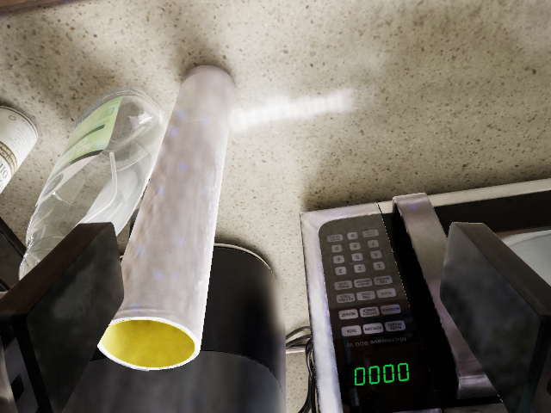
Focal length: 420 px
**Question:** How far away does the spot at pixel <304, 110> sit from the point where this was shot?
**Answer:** 43.4 centimetres.

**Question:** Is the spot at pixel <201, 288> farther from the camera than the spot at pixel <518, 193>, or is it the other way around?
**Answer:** The spot at pixel <518, 193>.

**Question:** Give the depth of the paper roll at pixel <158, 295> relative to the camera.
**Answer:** 19.6 centimetres.

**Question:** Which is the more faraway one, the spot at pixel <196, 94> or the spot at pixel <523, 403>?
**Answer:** The spot at pixel <196, 94>.

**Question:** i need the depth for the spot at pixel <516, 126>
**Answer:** 45.4 centimetres.

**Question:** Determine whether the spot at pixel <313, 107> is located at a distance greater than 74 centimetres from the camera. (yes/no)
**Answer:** No.

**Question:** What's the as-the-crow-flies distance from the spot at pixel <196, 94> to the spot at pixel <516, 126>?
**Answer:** 34.1 centimetres.

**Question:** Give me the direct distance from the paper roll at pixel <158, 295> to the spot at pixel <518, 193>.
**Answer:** 41.2 centimetres.

